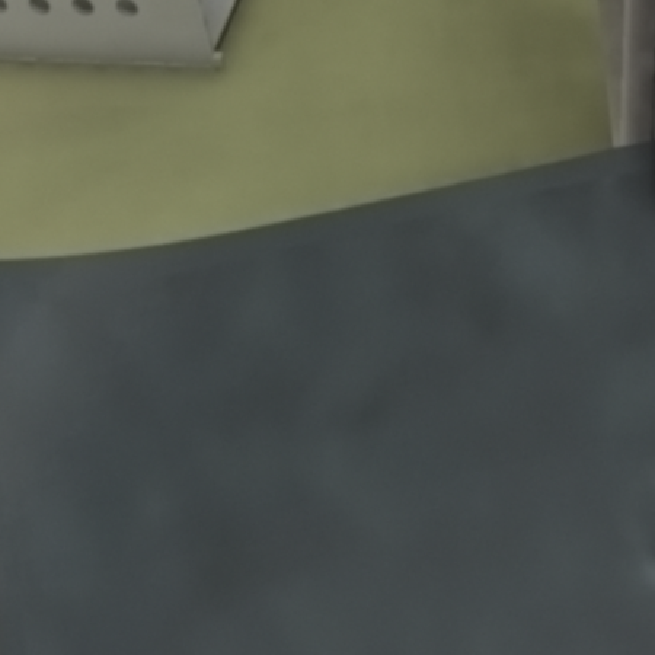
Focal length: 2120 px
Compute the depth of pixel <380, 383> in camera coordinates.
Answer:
460 mm
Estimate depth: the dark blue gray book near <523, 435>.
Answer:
451 mm
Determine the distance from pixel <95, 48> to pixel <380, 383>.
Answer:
288 mm
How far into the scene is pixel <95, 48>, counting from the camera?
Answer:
713 mm
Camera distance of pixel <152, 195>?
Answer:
670 mm
